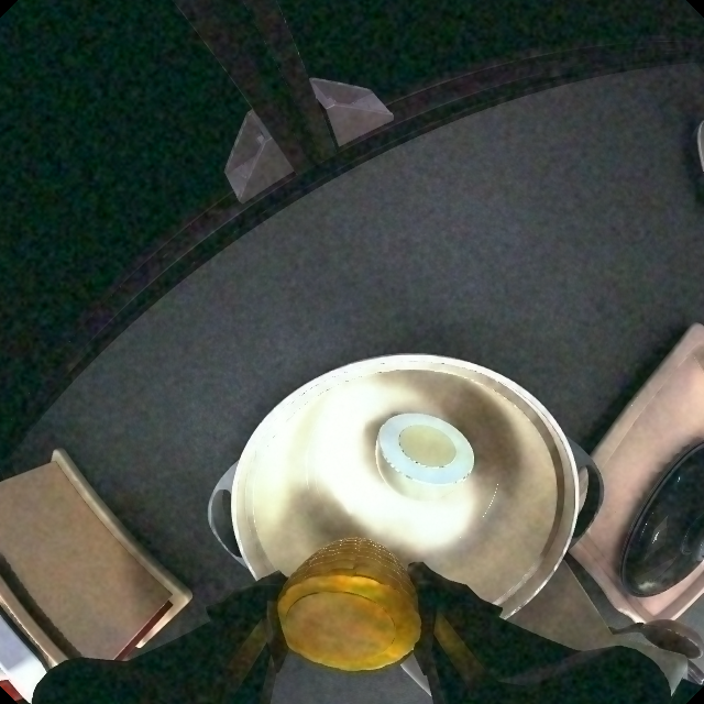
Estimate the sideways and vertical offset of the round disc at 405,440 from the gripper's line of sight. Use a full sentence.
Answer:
In the wrist camera view, aligning the jaws with the round disc at 405,440 takes a move of 2.0 centimeters right and 4.1 centimeters up.
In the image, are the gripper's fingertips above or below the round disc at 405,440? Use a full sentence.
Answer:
In the image, the gripper's fingertips are below the round disc at 405,440.
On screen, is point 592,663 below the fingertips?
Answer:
Yes.
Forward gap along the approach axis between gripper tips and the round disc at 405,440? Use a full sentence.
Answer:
The fingertips would draw even with the round disc at 405,440 after a forward move of 3.3 centimeters.
